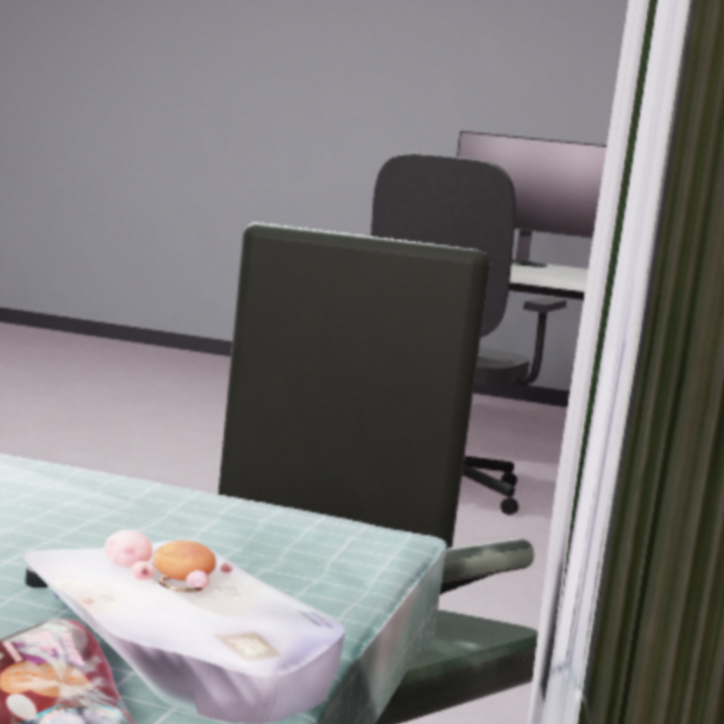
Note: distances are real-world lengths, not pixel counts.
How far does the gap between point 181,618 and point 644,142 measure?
74.9 cm

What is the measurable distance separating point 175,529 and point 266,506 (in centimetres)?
14.3

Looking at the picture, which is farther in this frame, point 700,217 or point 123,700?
point 700,217

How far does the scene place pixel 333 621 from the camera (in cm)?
90.8

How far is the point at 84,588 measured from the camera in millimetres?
911

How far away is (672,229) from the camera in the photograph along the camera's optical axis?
129.5 centimetres

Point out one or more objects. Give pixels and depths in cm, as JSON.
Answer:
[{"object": "light purple tissue pack", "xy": [247, 646], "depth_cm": 86.6}, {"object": "snack packet", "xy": [37, 674], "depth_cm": 83.3}]

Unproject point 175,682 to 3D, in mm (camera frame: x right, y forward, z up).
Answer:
(-123, 847, -212)

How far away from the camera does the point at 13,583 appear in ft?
3.466

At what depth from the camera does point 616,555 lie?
4.461 feet

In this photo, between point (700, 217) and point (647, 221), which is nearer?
point (700, 217)

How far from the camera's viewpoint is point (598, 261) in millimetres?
1615

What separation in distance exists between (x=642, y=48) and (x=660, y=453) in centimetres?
53.8

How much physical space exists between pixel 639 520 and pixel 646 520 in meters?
0.021

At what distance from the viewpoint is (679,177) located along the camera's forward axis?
1.295 meters

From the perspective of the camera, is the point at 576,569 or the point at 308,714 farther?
the point at 576,569

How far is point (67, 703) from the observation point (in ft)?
2.613

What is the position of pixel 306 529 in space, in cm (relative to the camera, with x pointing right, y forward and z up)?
(-5.6, 131.1, -16.9)
